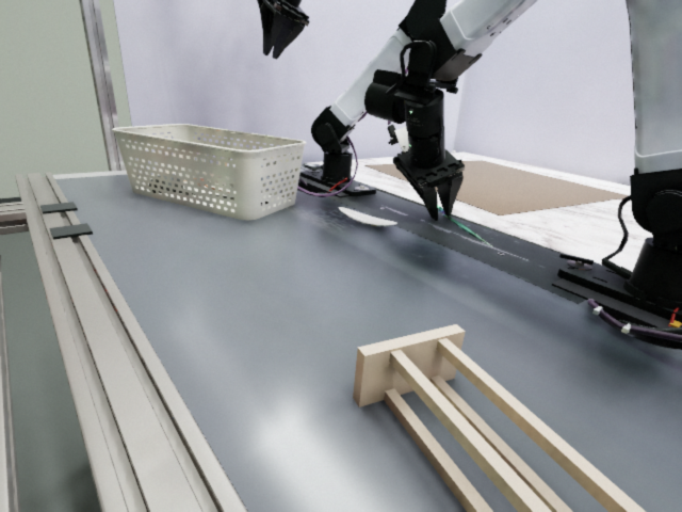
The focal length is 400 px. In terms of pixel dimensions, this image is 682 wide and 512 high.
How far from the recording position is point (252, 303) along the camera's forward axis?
1.304 feet

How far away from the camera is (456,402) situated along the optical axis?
277 millimetres

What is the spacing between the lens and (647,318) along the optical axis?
41.7 centimetres

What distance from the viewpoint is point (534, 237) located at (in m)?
0.641

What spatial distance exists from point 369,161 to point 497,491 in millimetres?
1042

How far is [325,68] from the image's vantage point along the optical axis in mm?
1101

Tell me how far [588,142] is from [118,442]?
135.8 centimetres

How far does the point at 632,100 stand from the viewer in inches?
42.51

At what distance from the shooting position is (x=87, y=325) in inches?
13.57

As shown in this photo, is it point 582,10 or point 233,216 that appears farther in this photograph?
point 582,10

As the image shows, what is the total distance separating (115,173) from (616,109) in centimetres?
130.3

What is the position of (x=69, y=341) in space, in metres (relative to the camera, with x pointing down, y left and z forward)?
(0.070, 0.221, 0.323)

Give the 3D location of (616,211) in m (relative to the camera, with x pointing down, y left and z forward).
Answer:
(-0.092, -0.574, 0.827)

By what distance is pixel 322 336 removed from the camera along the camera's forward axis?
35.4 centimetres

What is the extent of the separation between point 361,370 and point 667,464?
0.201 metres

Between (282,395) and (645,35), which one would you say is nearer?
(282,395)

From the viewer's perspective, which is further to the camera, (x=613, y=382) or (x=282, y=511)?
(x=613, y=382)
